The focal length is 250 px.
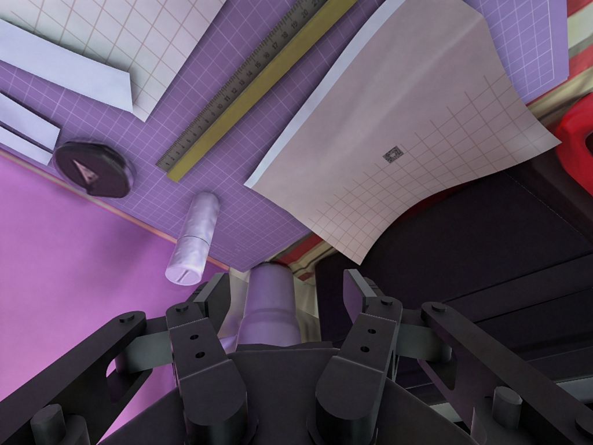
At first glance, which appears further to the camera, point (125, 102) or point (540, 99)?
point (540, 99)

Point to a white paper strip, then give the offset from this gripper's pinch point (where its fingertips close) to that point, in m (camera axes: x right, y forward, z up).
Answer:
(50, 58), offset (-0.180, 0.038, 0.162)

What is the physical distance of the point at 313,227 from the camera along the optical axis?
0.328 metres

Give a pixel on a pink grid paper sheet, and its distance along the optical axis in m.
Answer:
[435,118], 0.228 m

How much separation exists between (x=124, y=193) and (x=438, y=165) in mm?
341

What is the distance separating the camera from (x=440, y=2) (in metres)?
0.178

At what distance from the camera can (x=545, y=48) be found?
20.6 centimetres

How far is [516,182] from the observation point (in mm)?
263

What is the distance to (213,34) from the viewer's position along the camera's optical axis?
189mm

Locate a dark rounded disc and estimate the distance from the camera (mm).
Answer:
(117,177), 251 mm

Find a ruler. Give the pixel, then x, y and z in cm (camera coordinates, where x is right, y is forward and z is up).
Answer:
(235,105), at (-5.4, 21.6, 10.3)

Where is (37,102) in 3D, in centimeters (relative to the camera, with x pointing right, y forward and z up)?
(-22.9, 21.7, 10.6)

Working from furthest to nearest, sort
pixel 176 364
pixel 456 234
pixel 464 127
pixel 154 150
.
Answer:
pixel 456 234
pixel 154 150
pixel 464 127
pixel 176 364

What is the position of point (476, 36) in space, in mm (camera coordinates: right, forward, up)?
(133, 181, 137)

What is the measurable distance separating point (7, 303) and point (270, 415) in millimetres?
277

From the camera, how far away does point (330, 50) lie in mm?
200

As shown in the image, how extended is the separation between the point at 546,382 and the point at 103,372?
122 millimetres

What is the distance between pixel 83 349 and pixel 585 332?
29.9 cm

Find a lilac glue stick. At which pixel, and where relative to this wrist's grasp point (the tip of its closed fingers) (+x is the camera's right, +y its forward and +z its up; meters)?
(198, 214), offset (-0.101, 0.118, 0.047)

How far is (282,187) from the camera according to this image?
0.286m

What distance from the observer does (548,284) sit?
0.207 m

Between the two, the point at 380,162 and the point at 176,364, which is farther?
the point at 380,162
